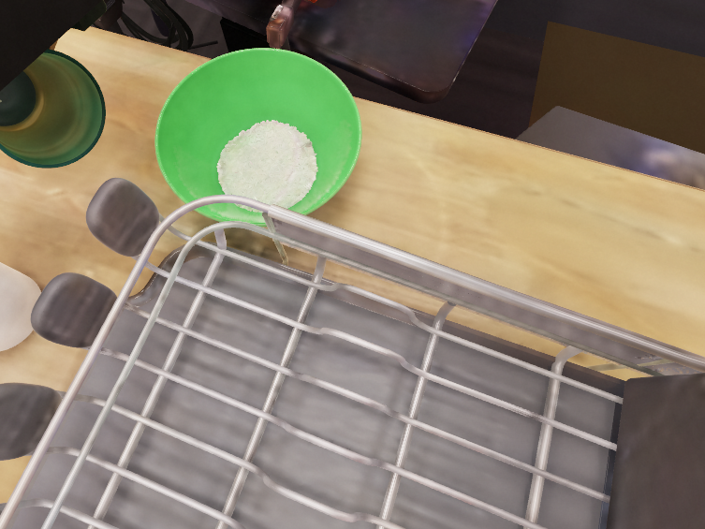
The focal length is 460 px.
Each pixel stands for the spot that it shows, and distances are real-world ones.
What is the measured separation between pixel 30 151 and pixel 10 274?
9.5 cm

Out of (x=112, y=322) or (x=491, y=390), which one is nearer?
(x=112, y=322)

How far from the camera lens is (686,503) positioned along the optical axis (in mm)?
242

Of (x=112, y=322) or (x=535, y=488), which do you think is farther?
(x=535, y=488)

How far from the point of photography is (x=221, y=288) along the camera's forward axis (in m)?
0.347

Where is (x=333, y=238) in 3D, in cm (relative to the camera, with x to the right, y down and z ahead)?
(-1.3, -1.7, 26.5)

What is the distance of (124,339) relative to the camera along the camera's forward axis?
1.095 ft

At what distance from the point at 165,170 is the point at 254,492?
0.231m

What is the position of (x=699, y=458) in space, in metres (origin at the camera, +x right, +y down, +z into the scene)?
(0.162, 0.090, 0.242)

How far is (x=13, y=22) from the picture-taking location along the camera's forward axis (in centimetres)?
15.4

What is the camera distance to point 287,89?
0.386 m

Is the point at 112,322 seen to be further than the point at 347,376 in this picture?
No

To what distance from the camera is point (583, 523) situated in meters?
0.314

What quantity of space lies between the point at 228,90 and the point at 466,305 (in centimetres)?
26.3

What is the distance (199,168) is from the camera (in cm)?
37.5

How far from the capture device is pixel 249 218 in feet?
1.202

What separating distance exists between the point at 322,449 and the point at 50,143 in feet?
0.950
